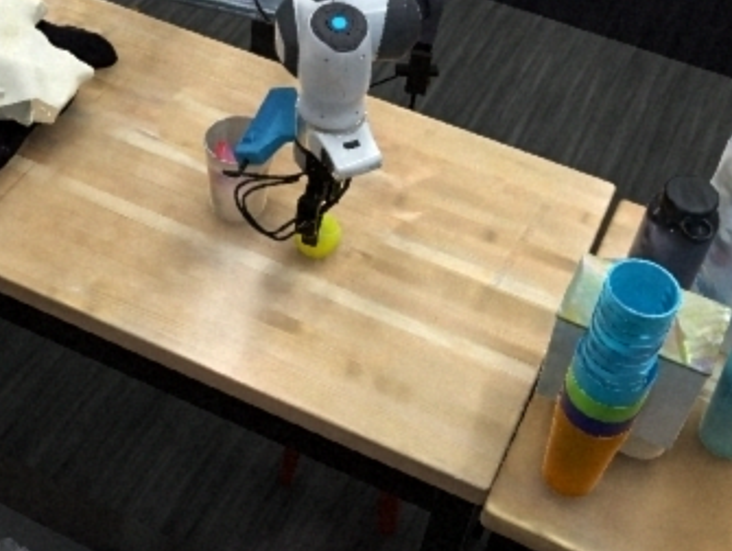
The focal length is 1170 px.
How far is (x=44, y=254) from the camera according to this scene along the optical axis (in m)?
1.583

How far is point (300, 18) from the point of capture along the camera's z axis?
1.391m

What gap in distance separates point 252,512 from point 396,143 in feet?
3.388

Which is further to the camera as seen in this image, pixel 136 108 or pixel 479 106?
pixel 479 106

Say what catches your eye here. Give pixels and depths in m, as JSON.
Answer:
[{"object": "tall orange cup", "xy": [580, 469], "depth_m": 1.367}]

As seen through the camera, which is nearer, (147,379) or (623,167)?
(147,379)

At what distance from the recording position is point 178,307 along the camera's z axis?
154.9 centimetres

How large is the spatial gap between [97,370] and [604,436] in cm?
165.5

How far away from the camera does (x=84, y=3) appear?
1959 millimetres

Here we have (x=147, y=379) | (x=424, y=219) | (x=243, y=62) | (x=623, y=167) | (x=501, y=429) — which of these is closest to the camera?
(x=501, y=429)

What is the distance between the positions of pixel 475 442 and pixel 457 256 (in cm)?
30.8

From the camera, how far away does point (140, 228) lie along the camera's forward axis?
1.634 metres

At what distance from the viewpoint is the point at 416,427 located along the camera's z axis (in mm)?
1467

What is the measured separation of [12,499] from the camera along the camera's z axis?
2463 millimetres

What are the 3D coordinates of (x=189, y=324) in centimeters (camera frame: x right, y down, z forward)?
(-23.3, 6.4, 153.2)

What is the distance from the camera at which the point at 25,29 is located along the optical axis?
69.32 inches

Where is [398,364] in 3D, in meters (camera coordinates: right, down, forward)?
(0.042, 0.114, 1.528)

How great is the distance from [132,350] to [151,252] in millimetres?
149
